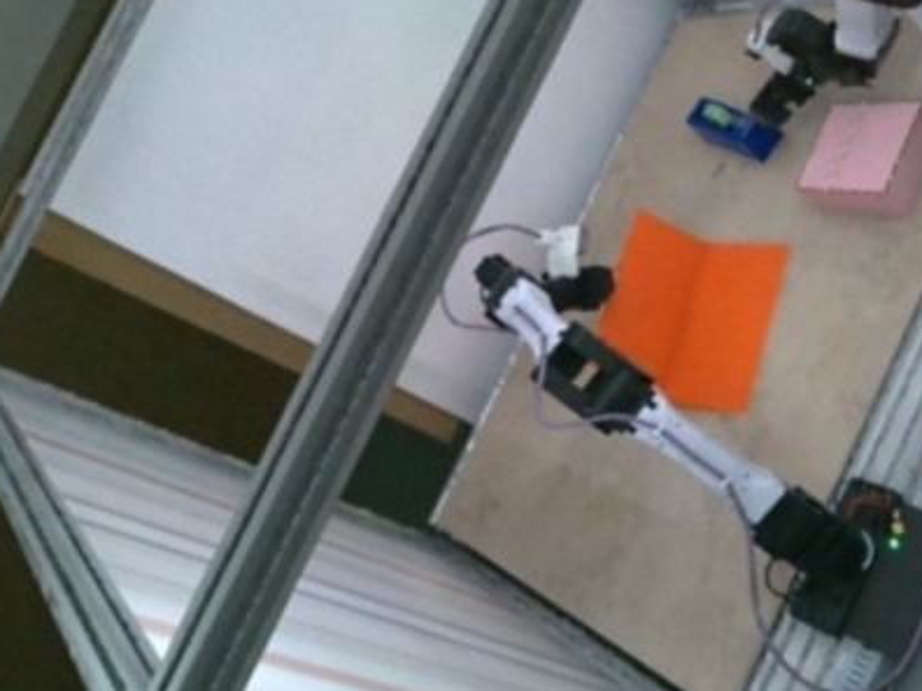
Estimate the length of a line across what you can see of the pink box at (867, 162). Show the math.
True span ~ 16.3 cm
Edges: (847, 211), (893, 102)
Span in the image = sqrt((893 - 847)**2 + (211 - 102)**2) = 118 px
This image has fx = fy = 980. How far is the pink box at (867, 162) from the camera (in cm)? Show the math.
Distance from the camera = focal length * true span / span in the image = 980 * 16.3 / 118 = 135.4 cm
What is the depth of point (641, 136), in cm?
188.7
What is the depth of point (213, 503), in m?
1.38
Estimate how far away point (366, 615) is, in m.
1.17
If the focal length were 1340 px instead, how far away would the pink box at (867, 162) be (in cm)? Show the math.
Distance from the camera = focal length * true span / span in the image = 1340 * 16.3 / 118 = 185.1 cm
